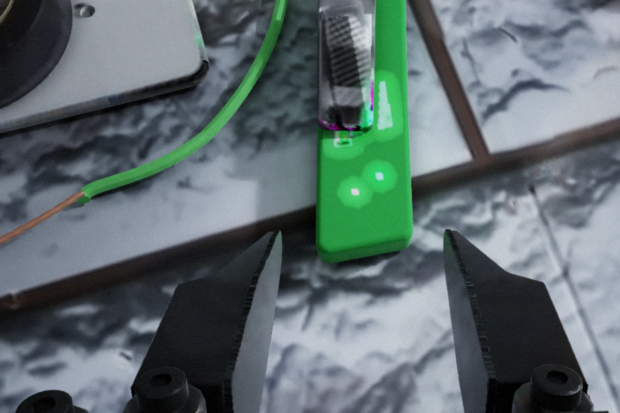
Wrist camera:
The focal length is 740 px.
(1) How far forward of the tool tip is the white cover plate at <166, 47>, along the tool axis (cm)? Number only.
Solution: 6.8
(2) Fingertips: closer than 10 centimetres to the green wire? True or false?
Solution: True.
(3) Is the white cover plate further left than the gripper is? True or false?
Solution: True.
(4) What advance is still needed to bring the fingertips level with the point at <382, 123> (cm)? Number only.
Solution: 4.5
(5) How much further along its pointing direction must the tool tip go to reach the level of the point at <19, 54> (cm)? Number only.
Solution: 5.0
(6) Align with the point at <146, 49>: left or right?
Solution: left
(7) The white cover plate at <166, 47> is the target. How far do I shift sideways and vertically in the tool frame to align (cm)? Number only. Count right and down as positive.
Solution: [-5.6, -2.6]
